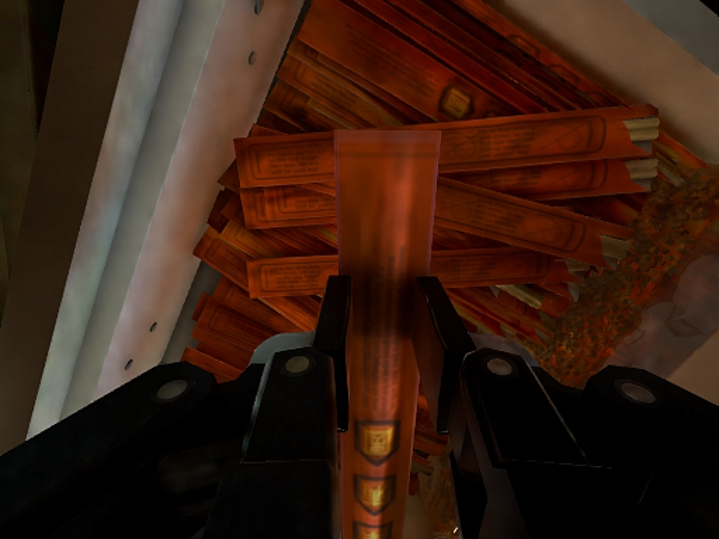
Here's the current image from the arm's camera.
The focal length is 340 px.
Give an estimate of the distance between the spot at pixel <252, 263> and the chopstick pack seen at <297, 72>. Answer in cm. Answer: Roughly 11.4 cm.
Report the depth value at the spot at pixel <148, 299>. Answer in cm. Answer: The spot at pixel <148, 299> sits about 19.2 cm away.
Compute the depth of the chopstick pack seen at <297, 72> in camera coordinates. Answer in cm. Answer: Somewhere near 19.3 cm.
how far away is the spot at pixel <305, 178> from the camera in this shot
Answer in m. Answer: Depth: 0.188 m.
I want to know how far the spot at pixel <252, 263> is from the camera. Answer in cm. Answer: 21.8 cm, roughly.
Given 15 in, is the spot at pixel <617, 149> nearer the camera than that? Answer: Yes.
